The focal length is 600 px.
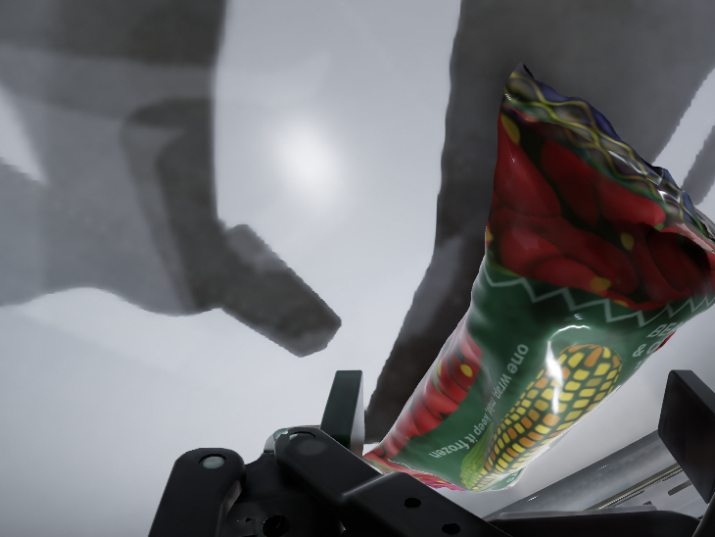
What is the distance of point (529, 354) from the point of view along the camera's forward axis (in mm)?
115

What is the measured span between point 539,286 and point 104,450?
5.70 inches

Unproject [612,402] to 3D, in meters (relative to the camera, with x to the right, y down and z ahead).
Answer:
(0.136, 0.071, 0.294)

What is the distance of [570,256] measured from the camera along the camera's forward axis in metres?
0.101

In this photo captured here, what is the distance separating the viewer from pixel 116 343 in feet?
0.444

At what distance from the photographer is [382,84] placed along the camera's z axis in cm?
10.2

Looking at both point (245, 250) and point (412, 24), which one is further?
point (245, 250)

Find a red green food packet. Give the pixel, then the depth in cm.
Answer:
(544, 309), 10.6 cm

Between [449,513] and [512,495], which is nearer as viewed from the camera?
[449,513]

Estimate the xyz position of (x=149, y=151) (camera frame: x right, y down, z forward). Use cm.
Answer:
(-3.6, -2.0, 9.8)

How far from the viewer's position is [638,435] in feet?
1.293

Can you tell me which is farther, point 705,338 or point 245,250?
point 705,338

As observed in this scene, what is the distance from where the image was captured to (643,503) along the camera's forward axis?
1.281 feet

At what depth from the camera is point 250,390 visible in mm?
171

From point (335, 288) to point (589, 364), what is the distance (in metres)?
0.062

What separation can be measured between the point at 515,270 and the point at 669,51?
6.3 cm

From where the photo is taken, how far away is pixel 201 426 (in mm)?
180

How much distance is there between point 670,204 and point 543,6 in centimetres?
4.2
